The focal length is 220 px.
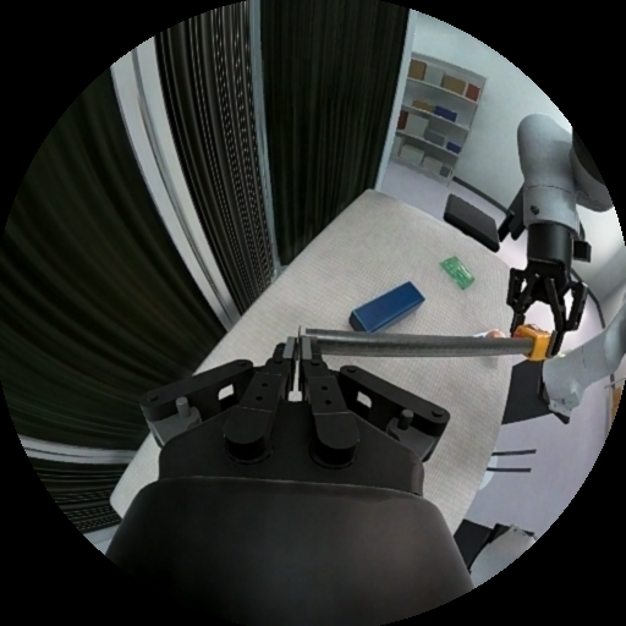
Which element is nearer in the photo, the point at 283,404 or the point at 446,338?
the point at 283,404

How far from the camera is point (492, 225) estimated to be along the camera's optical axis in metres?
1.104

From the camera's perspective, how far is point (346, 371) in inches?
4.16

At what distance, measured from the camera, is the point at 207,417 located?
3.26 inches

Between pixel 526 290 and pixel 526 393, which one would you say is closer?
pixel 526 290

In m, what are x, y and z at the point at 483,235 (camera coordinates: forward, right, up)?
(1.021, 1.059, 0.482)

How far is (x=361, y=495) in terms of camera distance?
2.2 centimetres

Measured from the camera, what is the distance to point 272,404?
6.9 cm

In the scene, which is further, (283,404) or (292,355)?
(292,355)

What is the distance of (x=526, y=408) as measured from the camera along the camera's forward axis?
1.291ft

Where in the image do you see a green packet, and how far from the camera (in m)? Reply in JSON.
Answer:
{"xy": [465, 279], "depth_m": 0.488}

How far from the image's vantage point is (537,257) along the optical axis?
0.167m

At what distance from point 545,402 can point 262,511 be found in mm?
721

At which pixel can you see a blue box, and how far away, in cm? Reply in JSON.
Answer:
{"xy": [405, 296], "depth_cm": 40.4}

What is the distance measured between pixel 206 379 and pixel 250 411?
0.038 meters

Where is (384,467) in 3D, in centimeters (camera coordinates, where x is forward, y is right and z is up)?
(5.0, 2.0, -4.4)

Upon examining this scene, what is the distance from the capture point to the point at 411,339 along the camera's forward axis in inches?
6.44

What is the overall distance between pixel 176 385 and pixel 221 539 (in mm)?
80

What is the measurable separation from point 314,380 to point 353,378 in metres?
0.023
